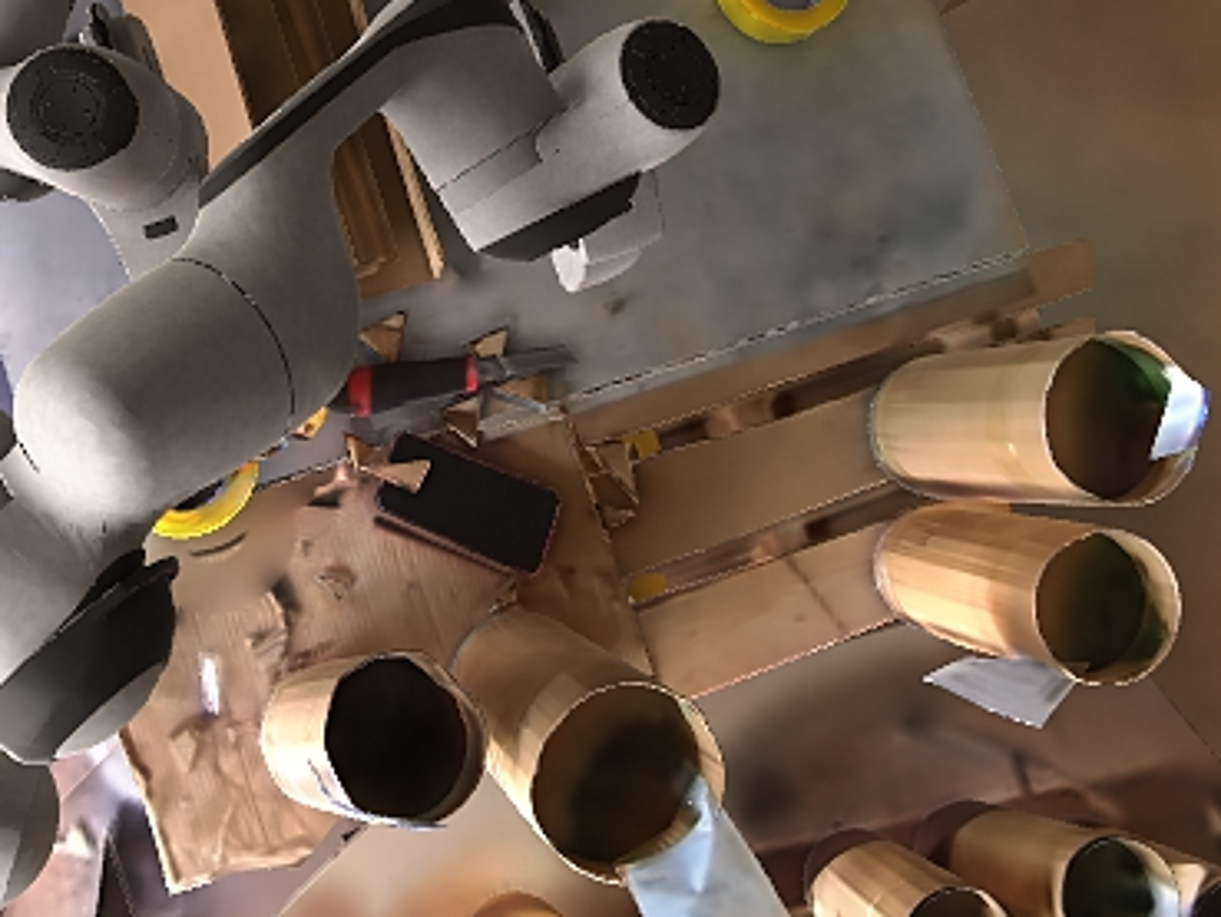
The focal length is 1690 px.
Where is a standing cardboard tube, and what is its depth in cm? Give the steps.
Position in the image: (415, 776)
Opposite edges: (375, 656), (375, 823)
Apparent size = 823 − 656 = 167 px
Physical size ≈ 12.1 cm
Depth = focal length × physical size / apparent size = 1690 × 12.1 / 167 = 122.4 cm
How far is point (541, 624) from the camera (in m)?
1.399
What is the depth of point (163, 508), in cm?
81.8
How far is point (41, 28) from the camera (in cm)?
99.9
